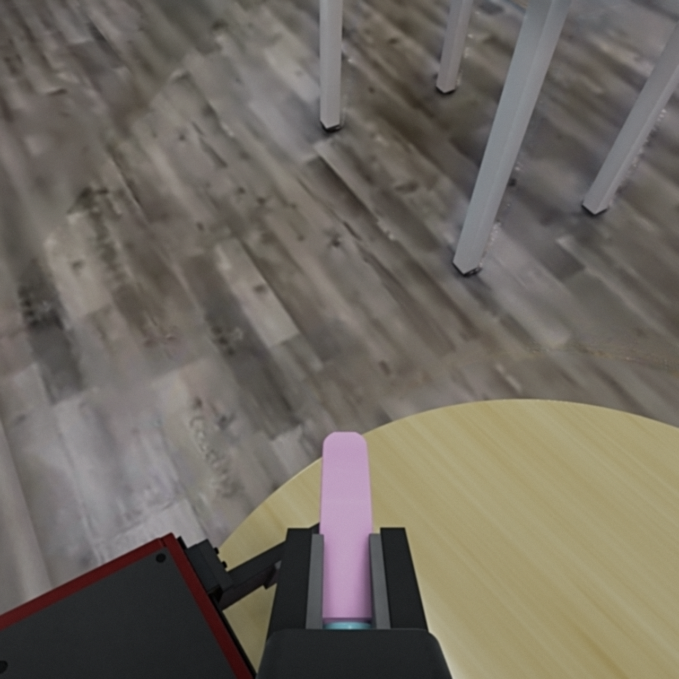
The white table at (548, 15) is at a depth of 88.9 cm.
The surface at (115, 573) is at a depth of 23.9 cm.
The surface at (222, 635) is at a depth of 23.5 cm.
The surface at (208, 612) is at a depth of 23.9 cm.
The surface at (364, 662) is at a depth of 6.4 cm.
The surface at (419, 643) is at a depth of 6.8 cm.
